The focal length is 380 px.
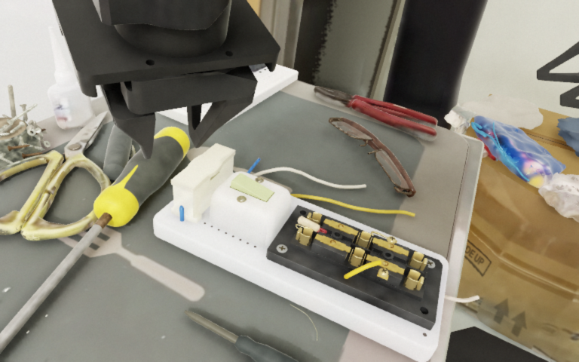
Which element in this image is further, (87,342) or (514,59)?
(514,59)

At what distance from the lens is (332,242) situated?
28.0 centimetres

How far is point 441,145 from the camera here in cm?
50.9

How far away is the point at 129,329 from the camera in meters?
0.245

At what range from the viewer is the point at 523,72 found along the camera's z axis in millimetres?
1612

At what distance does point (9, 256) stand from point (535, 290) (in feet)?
3.447

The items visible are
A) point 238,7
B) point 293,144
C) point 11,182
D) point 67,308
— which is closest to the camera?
point 238,7

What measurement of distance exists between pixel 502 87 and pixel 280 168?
165.8 cm

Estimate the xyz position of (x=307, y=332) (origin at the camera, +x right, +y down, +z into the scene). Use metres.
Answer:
(0.013, 0.104, 0.262)

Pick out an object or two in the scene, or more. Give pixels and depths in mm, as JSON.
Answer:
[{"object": "white glue bottle", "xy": [71, 111], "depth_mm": 407}, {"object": "yellow scissors", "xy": [31, 214], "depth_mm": 299}, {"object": "blue bag", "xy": [517, 156], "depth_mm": 820}, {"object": "white power strip", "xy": [304, 242], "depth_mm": 286}, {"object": "yellow grey handled screwdriver", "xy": [142, 173], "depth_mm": 327}]

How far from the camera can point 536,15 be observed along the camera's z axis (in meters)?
1.501

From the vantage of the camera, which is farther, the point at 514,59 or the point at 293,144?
the point at 514,59

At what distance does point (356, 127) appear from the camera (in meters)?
0.465

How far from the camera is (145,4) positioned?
153mm

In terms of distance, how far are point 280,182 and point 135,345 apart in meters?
0.207

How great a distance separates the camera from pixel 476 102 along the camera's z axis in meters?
1.080

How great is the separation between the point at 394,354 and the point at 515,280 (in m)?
0.854

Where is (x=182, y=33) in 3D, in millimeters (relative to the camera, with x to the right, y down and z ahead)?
(-49, -67, 173)
